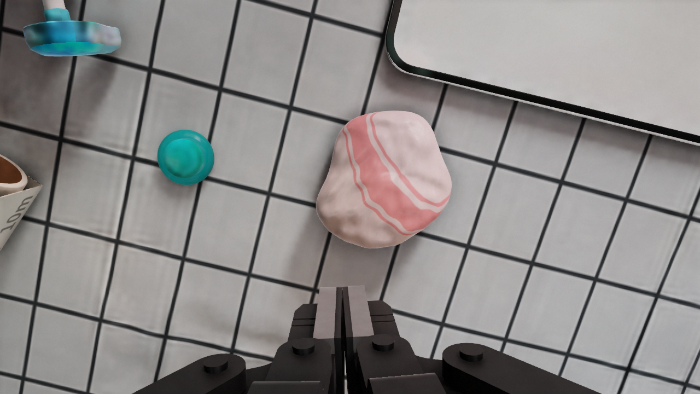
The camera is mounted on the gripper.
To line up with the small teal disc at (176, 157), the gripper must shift left.
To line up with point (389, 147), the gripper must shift right.
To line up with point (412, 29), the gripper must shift right.
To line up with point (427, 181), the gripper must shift right.
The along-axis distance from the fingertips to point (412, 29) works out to 13 cm.
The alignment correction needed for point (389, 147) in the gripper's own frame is 2 cm to the right and 4 cm up.
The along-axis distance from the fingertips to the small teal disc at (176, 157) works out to 12 cm.
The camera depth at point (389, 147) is 25 cm.
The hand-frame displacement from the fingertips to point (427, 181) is 4 cm to the right, 3 cm up and 11 cm forward.
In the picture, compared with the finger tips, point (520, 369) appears lower.
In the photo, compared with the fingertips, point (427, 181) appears higher.
